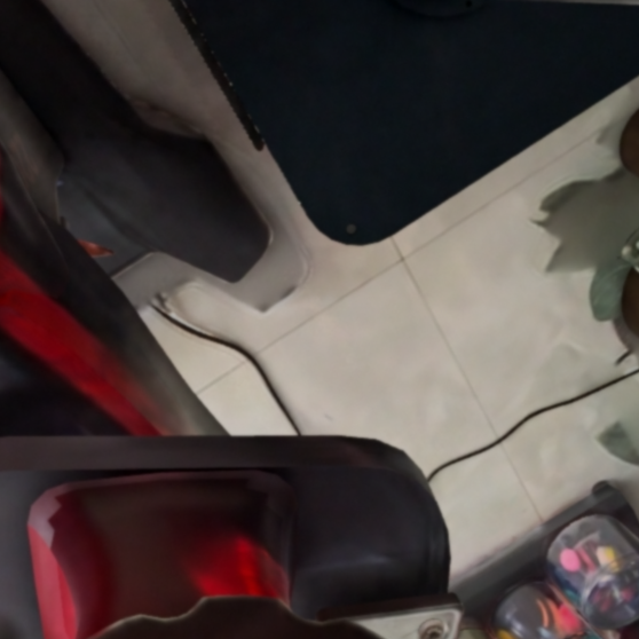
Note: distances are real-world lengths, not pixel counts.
Q: How far does the point at (371, 498) sit from the point at (215, 608)?
A: 16.5 cm
Q: Estimate the distance from the camera to the point at (215, 608).
A: 9.5 cm
Q: Which object lies further away from the lens, the point at (127, 123) or the point at (371, 498)?
A: The point at (127, 123)
Q: Distance of the point at (257, 87) from the lens?
A: 80.2 cm
Q: If I drew a straight line from the point at (6, 519) to the point at (451, 615), how long would it be?
A: 14.7 cm
